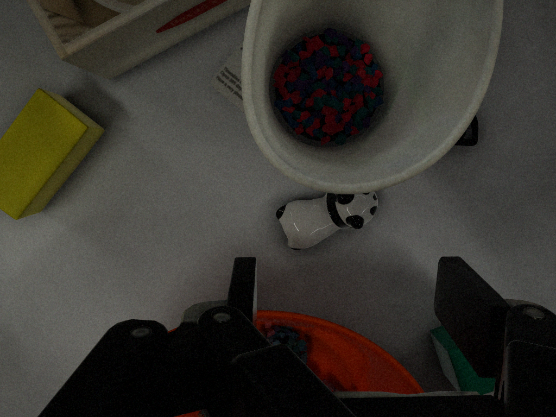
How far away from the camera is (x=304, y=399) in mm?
81

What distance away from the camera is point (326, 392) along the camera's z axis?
0.08 metres

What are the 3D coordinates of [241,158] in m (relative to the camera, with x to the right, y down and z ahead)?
(-0.020, -0.028, 0.262)

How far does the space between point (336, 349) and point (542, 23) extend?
0.21 m

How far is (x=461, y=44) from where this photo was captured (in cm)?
16.5

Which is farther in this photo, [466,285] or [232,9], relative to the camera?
[232,9]

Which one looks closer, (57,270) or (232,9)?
(232,9)

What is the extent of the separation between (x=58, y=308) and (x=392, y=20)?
0.762 ft

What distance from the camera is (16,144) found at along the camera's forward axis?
0.23 meters

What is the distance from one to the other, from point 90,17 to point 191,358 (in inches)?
8.16

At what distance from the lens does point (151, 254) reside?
0.877 feet

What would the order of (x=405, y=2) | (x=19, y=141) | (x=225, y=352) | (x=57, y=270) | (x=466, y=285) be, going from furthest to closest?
1. (x=57, y=270)
2. (x=19, y=141)
3. (x=405, y=2)
4. (x=466, y=285)
5. (x=225, y=352)

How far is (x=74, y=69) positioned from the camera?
25.4 centimetres

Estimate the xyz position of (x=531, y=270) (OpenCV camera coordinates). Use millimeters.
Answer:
(147, 36, 275)

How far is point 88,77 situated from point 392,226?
18.5 cm

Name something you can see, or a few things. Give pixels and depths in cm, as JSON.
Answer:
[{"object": "panda toy", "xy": [295, 224], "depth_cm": 25.4}, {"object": "yellow block", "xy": [40, 142], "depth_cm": 23.0}]

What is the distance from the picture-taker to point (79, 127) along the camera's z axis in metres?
0.23

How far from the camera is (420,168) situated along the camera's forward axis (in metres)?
0.15
